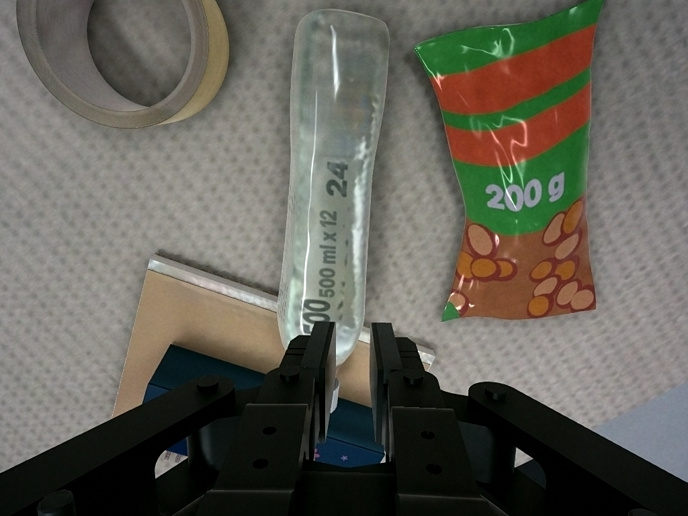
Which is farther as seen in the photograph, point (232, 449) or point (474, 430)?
point (474, 430)

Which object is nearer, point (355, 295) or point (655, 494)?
point (655, 494)

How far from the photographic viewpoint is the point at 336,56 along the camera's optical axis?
0.23 m

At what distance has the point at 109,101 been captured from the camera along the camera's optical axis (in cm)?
25.4

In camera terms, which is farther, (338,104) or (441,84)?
(441,84)

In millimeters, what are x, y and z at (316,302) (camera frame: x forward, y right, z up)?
(268, -16, -25)

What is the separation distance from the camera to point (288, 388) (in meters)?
0.11

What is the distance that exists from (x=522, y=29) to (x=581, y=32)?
0.118 ft

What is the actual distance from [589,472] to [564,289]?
264mm

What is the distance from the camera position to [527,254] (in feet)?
0.95

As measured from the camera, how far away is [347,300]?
27.4cm

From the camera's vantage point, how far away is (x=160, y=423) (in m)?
0.09

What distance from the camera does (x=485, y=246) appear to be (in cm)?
29.7

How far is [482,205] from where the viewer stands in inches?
11.31

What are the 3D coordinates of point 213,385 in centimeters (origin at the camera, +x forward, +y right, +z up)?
(10.6, -3.0, -2.9)

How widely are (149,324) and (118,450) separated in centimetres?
25.0

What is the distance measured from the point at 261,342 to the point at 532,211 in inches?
7.72
